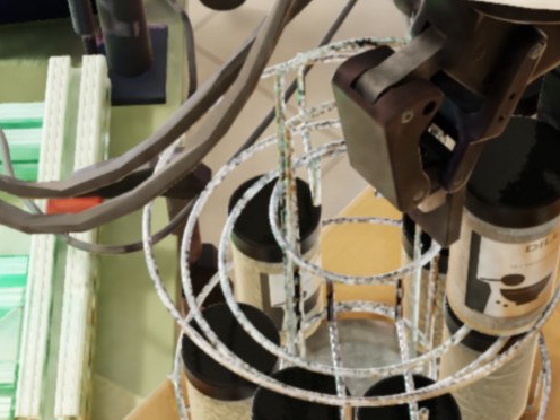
(1) Give me the range from the camera to pixel [330, 22]. Roughly is fine.
Solution: Its depth is about 84 in.
(2) Give me the range from the camera to the metal spice rack at [362, 339]. Roughly is fine.
Solution: Its depth is about 31 in.
(3) Give me the range from the camera to pixel [210, 162]. Roughly is fine.
Solution: Its depth is about 79 in.
(4) Give me the range from the camera to pixel [367, 269]. Roughly is fine.
Solution: Its depth is about 32 in.
(5) Give me the range from the camera to pixel [171, 0]. Roughly is fine.
Solution: Its depth is about 42 in.
